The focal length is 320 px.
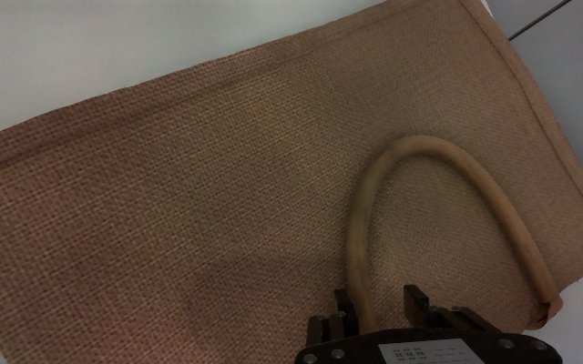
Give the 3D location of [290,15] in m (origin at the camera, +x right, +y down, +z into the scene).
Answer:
(-0.001, -0.127, 0.247)

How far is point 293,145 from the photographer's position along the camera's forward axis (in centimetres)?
20.2

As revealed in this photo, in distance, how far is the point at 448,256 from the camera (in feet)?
0.736

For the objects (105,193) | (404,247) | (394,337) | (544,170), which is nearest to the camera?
(394,337)

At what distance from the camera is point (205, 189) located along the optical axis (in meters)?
0.175

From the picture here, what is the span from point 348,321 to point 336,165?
9.9 centimetres

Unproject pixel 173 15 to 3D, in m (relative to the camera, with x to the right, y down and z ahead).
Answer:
(-0.081, -0.115, 0.221)

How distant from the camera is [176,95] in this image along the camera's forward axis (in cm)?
17.0

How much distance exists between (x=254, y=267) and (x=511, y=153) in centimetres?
21.0

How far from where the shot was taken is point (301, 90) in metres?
0.207

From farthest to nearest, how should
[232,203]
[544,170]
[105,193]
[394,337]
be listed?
[544,170] > [232,203] > [105,193] > [394,337]

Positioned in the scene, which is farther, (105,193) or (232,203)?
(232,203)

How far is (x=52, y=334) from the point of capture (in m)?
0.138

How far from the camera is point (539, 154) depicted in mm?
247

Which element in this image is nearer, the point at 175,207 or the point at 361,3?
the point at 175,207

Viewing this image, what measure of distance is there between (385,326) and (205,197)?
0.133 metres

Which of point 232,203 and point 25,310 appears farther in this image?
point 232,203

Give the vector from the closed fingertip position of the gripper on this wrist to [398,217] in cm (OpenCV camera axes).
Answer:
(2.7, -4.4, 4.3)

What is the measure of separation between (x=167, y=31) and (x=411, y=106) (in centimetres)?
17.8

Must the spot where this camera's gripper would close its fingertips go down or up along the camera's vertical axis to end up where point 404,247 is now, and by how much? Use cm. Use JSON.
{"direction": "up", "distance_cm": 2.4}

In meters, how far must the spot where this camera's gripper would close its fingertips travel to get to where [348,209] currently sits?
0.060

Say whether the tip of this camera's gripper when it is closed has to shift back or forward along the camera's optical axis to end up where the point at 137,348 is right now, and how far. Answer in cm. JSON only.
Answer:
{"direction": "back", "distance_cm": 3.1}

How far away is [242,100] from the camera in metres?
0.188

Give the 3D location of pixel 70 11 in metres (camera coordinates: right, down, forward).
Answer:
(-0.139, -0.108, 0.203)

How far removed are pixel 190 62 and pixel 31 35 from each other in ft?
0.302

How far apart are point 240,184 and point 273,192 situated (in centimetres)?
2.1

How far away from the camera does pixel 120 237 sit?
0.154m
